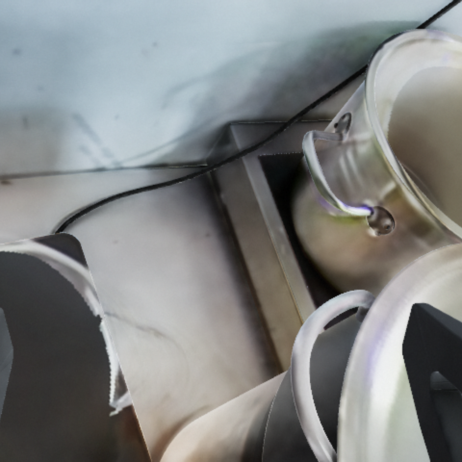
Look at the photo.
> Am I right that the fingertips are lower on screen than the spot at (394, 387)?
no
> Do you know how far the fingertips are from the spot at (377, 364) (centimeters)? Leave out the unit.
16.8
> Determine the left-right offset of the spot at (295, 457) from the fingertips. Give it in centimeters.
right: 5.0
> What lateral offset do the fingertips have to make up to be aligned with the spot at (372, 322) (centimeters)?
right: 8.3
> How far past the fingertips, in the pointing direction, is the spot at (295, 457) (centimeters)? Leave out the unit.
9.9
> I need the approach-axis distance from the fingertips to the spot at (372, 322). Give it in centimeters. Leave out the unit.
11.2
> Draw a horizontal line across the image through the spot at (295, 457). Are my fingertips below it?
no
